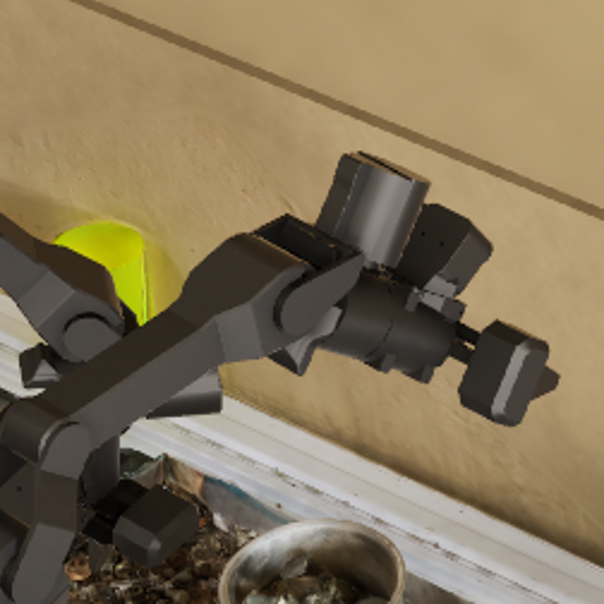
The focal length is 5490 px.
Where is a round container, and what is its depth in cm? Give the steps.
Pixel: (355, 547)
Edge pixels: (227, 560), (404, 560)
Size in the image = 404 - 227 = 177 px
Real size: about 13.2 cm
Distance from the camera = focal length * real size / size in the image = 5490 * 13.2 / 177 = 409.4 cm
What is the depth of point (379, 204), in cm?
357.4
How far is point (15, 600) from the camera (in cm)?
345.5
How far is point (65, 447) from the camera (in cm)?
346.1
